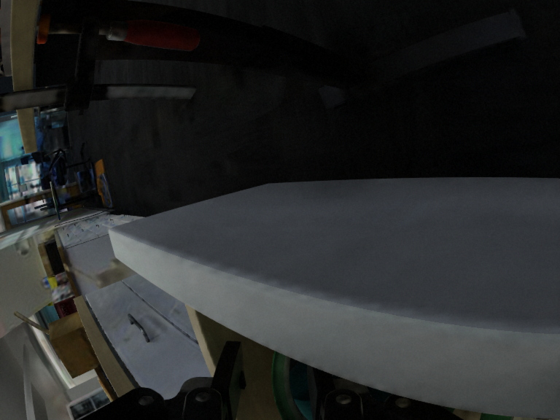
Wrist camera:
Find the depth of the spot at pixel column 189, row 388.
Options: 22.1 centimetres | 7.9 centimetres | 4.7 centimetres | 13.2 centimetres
7.9 centimetres
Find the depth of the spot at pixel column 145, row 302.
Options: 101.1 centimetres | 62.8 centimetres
62.8 centimetres
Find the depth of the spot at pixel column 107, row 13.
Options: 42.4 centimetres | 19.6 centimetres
19.6 centimetres
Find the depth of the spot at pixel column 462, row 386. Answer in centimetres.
2.7 centimetres.
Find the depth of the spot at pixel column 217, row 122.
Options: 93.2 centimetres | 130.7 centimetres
130.7 centimetres
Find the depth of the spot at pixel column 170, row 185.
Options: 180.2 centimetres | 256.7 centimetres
180.2 centimetres
